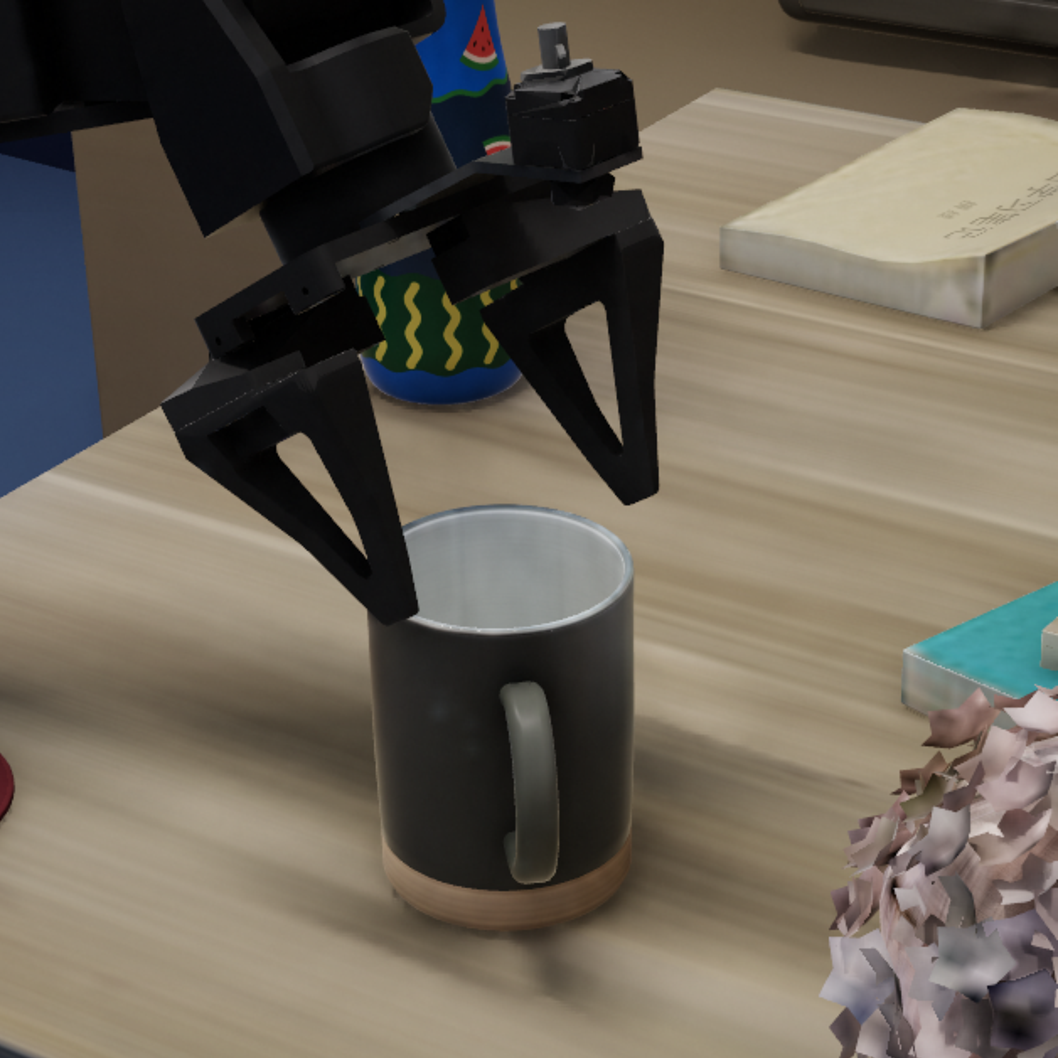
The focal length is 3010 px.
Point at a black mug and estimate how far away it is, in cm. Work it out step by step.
Location: (516, 775)
Endpoints: (499, 504), (504, 931)
Apparent size = √((504 - 499)² + (931 - 504)²) = 427 px
Physical size ≈ 12.9 cm
Depth = focal length · physical size / apparent size = 3010 · 12.9 / 427 = 90.9 cm
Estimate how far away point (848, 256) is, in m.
1.297
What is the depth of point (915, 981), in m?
0.652
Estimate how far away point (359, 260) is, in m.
0.838
